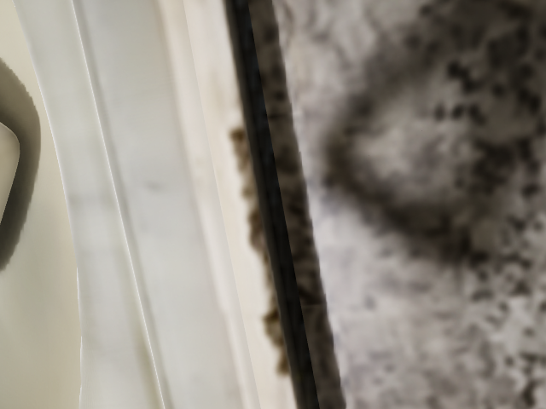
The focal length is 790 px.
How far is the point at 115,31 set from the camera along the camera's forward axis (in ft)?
0.541

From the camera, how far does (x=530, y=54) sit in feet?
0.518

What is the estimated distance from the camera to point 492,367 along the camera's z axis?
17.5cm

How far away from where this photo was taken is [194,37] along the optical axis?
0.521ft

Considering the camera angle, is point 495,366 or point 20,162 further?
point 20,162

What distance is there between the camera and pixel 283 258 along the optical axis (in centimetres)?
17.4

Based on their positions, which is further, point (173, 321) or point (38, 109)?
point (38, 109)

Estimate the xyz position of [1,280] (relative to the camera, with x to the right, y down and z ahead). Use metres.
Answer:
(-0.136, 0.038, 0.395)

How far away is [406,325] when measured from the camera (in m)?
0.178

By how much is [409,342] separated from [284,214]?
4.1cm

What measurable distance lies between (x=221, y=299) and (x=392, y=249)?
0.129 ft

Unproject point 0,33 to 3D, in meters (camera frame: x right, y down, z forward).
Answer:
(-0.119, -0.075, 0.344)

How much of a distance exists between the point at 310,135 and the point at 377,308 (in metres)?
0.042

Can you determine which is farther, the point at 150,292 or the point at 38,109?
the point at 38,109

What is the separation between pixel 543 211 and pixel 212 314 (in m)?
0.074

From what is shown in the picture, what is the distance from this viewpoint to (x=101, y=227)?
0.198 metres

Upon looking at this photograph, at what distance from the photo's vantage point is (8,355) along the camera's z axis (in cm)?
38.2

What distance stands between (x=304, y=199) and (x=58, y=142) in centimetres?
6.5

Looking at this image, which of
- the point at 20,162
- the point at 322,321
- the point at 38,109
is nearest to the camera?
the point at 322,321

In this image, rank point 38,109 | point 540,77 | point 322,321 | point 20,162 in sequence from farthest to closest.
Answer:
1. point 20,162
2. point 38,109
3. point 322,321
4. point 540,77

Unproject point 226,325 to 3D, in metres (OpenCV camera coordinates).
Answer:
(-0.010, 0.027, 0.173)

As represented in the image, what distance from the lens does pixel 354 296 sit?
0.590ft

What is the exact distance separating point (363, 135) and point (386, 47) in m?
0.019
